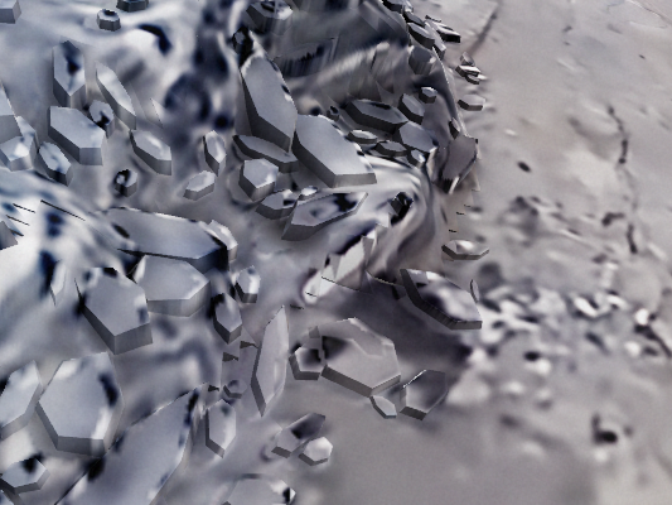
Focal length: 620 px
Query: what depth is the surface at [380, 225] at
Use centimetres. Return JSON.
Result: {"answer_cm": 16.4}
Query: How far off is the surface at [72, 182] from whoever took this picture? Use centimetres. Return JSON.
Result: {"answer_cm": 13.1}
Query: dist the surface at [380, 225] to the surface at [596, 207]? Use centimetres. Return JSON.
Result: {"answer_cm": 10.4}
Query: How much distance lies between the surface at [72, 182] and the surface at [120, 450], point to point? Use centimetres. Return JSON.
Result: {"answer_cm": 5.6}
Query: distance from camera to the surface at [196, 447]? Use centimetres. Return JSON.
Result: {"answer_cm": 13.0}
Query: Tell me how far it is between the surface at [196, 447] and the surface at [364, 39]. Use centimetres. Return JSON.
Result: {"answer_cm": 12.4}
